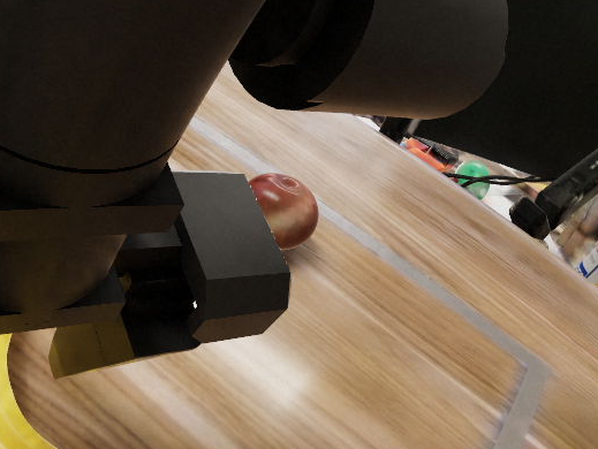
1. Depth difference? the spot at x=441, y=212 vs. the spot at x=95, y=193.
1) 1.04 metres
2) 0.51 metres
2)
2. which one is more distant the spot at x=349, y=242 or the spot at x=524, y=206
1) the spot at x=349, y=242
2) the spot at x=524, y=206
2)
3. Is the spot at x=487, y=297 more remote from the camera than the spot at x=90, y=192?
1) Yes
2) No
1)
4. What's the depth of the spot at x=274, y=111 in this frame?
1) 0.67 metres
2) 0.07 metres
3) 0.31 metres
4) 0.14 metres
1)
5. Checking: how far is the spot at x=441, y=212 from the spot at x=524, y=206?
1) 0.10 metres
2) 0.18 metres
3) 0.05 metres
2)
